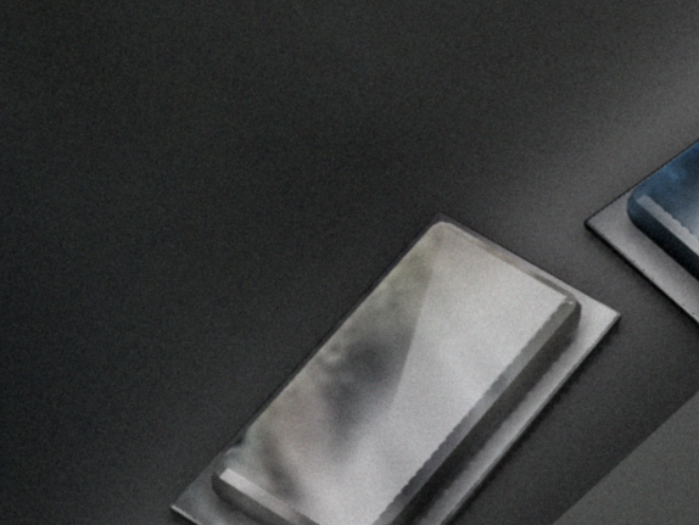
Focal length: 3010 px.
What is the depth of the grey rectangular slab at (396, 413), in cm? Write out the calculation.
Actual size ≈ 5.6 cm
Endpoints: (315, 345), (482, 485)
Size in pixels = √((482 − 315)² + (485 − 345)²) = 218 px
Distance = focal length × actual size / size in pixels = 3010 × 5.6 / 218 = 77.3 cm
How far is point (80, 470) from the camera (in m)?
0.765
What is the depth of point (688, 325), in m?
0.792
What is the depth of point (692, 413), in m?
0.775
